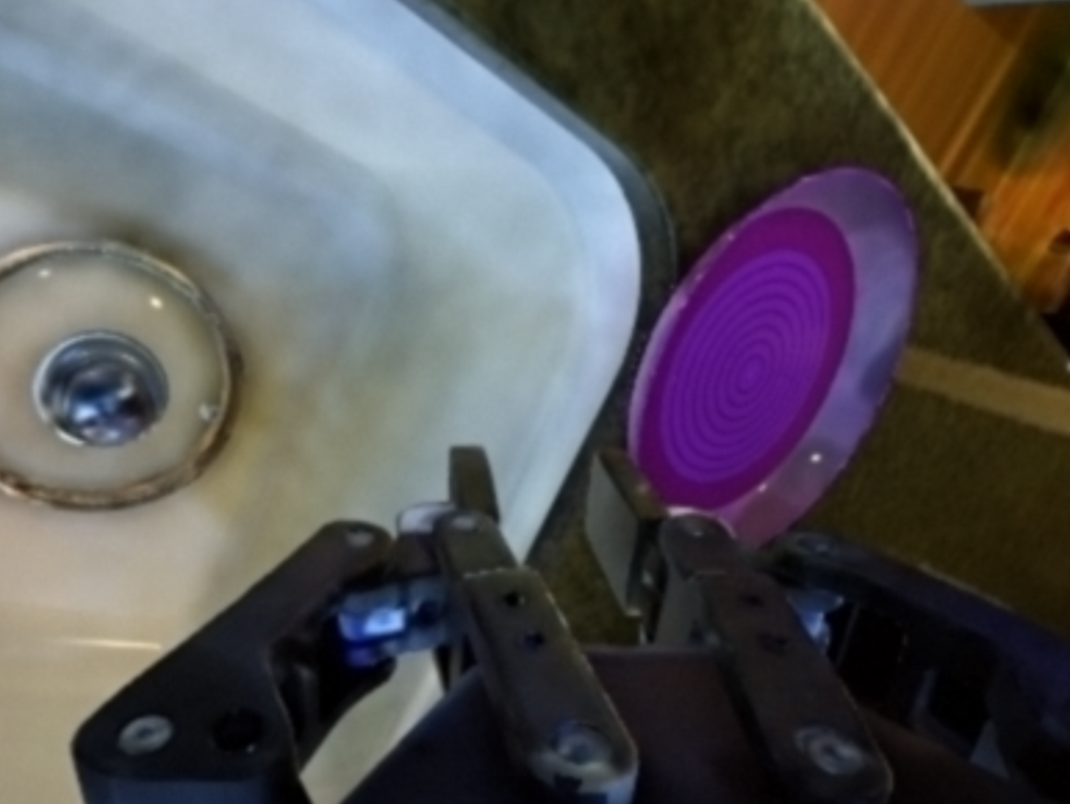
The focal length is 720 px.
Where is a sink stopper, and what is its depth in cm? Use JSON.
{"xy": [79, 414], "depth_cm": 36.4}
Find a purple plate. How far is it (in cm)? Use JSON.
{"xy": [802, 397], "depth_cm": 38.2}
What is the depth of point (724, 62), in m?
0.266
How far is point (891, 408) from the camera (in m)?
0.442
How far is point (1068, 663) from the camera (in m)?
0.095
